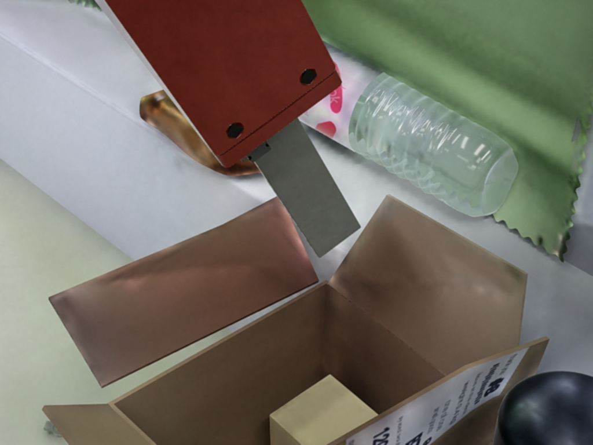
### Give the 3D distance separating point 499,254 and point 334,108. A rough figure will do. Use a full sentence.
The straight-line distance between point 499,254 and point 334,108 is 14 centimetres.

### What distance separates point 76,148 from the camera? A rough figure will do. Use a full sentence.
Along the camera's viewing axis, point 76,148 is 81 centimetres out.

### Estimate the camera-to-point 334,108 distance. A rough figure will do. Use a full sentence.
The estimated depth of point 334,108 from the camera is 66 centimetres.

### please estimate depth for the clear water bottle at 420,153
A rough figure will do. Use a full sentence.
The camera is separated from the clear water bottle at 420,153 by 62 centimetres.

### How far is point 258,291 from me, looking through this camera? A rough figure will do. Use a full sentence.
The estimated depth of point 258,291 from the camera is 60 centimetres.

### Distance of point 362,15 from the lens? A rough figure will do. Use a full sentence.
The range from the camera to point 362,15 is 65 centimetres.

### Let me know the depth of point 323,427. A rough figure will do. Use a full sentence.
Point 323,427 has a depth from the camera of 61 centimetres.

